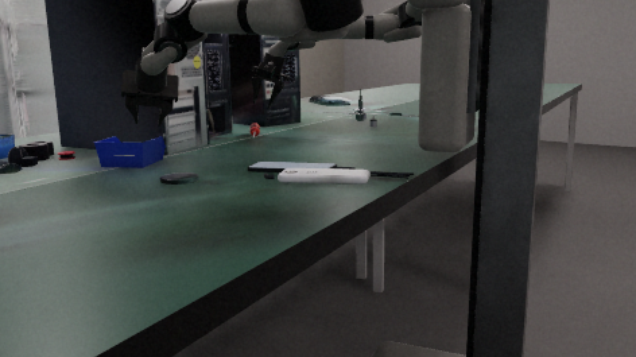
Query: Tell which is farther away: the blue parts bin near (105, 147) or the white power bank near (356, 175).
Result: the blue parts bin
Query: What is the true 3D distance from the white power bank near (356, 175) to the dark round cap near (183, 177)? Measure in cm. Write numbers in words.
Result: thirty-one centimetres
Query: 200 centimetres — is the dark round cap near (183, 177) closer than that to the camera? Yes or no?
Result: yes
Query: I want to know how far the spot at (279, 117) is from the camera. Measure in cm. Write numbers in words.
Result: one hundred ninety-three centimetres
